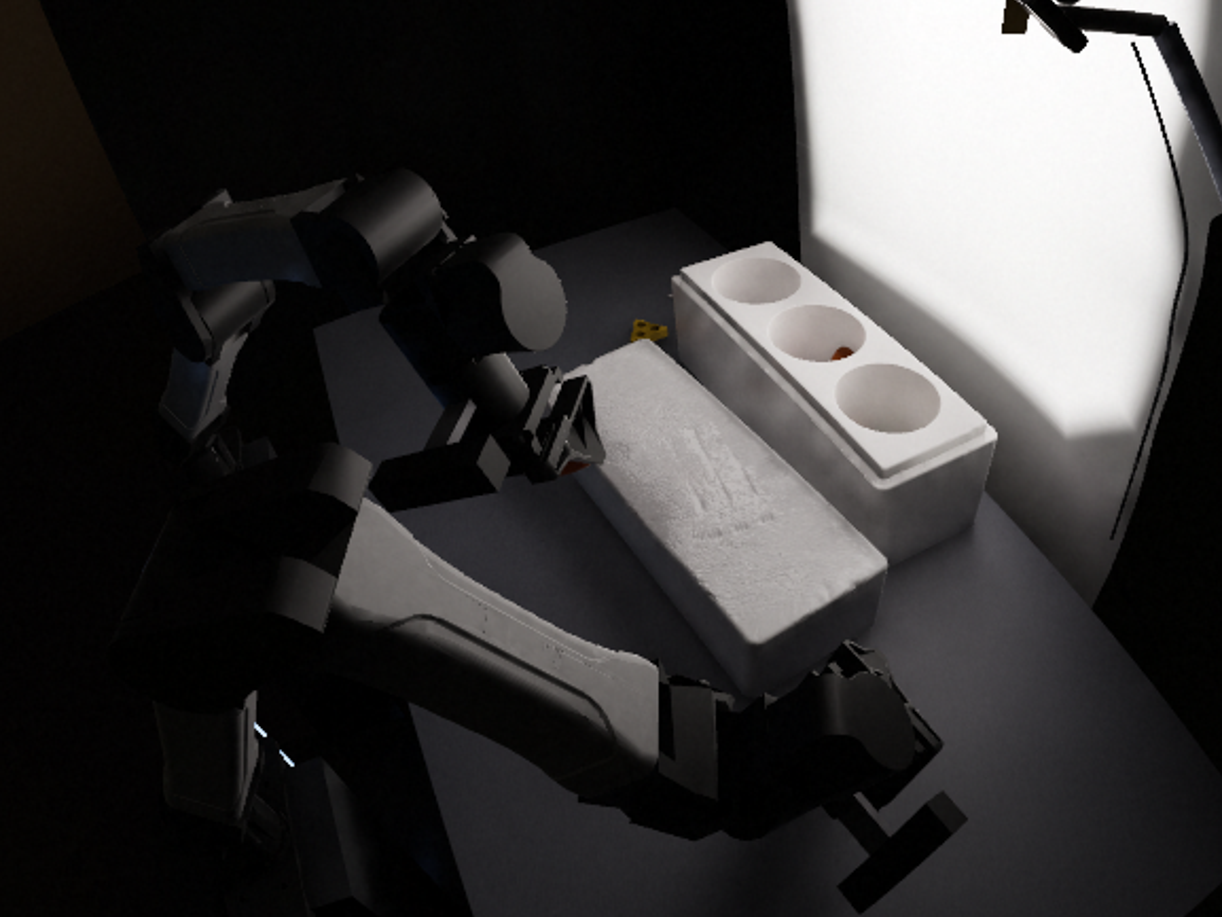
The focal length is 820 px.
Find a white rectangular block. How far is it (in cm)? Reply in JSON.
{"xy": [661, 473], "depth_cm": 74.5}
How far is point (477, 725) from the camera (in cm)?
37.0
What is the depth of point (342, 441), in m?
1.002
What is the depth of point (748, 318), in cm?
79.5
